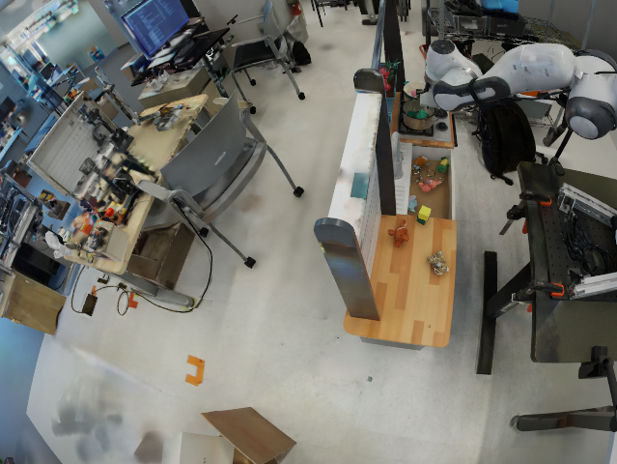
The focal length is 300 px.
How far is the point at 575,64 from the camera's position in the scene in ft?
1.131

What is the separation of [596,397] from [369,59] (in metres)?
2.997

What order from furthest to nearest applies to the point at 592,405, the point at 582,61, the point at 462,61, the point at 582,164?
the point at 582,164, the point at 592,405, the point at 462,61, the point at 582,61

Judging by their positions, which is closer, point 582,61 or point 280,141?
point 582,61

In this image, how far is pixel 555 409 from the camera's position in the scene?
0.850 metres

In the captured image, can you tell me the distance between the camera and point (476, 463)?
86.2cm

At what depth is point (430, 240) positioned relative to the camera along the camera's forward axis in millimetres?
842

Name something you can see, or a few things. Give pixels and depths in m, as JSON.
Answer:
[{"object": "chair", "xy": [200, 168], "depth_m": 1.154}]

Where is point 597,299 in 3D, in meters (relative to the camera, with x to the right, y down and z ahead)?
(0.743, 0.170, 0.484)

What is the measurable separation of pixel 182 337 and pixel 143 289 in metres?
0.377

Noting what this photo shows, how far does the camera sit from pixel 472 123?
5.686 feet

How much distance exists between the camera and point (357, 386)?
1189 mm

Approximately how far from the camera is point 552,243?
1.945ft

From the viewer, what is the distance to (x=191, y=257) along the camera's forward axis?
69.13 inches

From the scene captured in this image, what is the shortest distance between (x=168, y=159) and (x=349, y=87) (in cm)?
156.6

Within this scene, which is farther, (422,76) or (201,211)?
(422,76)

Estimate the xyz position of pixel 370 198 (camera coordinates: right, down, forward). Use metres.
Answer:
(0.144, -0.078, 0.673)

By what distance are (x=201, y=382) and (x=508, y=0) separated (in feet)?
8.317
